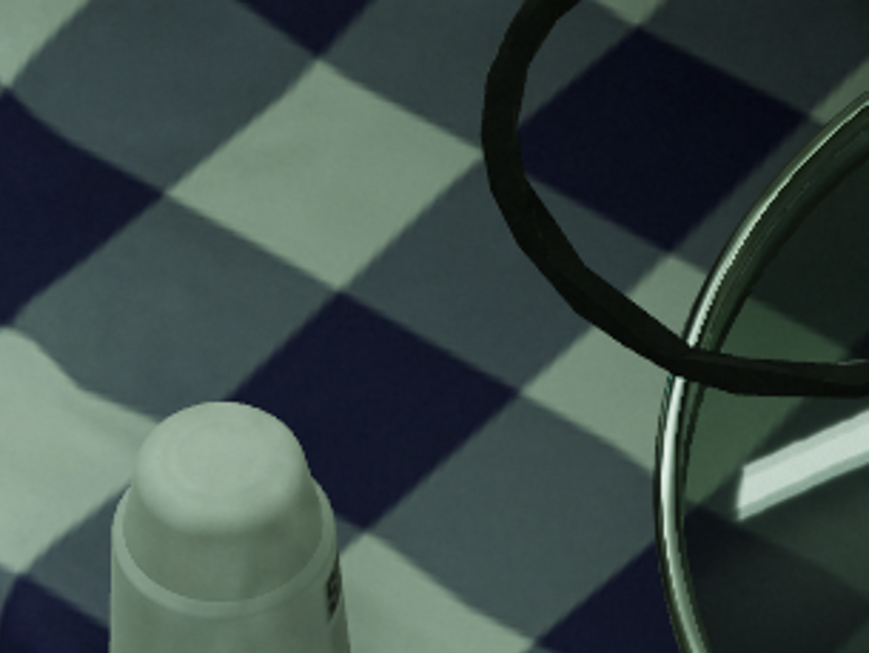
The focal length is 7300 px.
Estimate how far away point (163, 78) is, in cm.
137.1
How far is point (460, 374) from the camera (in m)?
1.323
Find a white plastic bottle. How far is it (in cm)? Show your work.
Location: (255, 588)
Edges: (111, 607), (344, 607)
Span in pixels = 344 - 111 = 233 px
True span ≈ 4.0 cm
Depth = focal length * true span / span in pixels = 7300 * 4.0 / 233 = 125.3 cm
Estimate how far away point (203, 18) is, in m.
1.380
